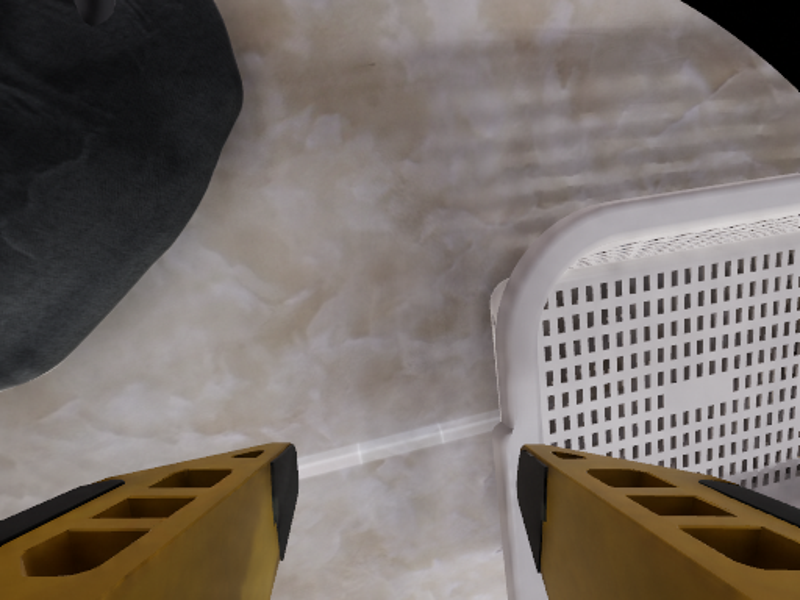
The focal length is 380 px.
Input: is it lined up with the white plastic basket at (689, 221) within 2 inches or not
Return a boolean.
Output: false
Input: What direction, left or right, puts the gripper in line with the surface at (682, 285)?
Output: right
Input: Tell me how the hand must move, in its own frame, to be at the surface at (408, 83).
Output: 0.1 inches to the right, 4.7 inches up and 5.3 inches forward
